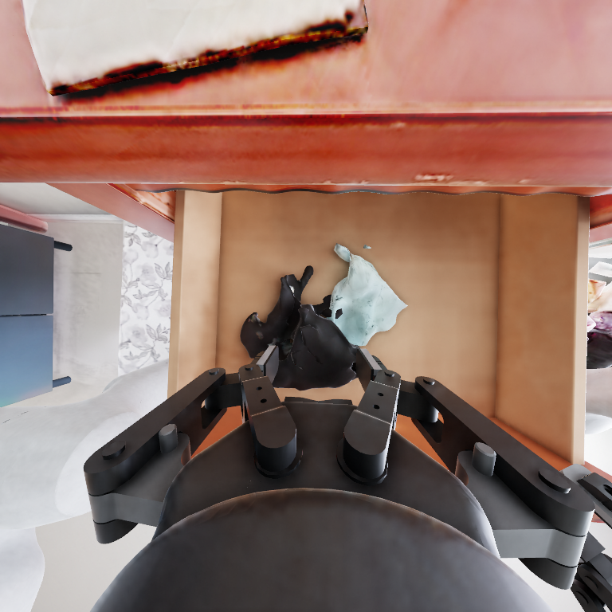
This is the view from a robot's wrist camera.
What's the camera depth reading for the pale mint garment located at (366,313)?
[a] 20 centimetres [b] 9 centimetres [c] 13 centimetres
a
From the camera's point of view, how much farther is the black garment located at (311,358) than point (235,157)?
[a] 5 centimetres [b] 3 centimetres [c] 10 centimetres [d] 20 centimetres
c
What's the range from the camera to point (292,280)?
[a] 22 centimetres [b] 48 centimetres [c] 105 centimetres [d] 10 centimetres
a
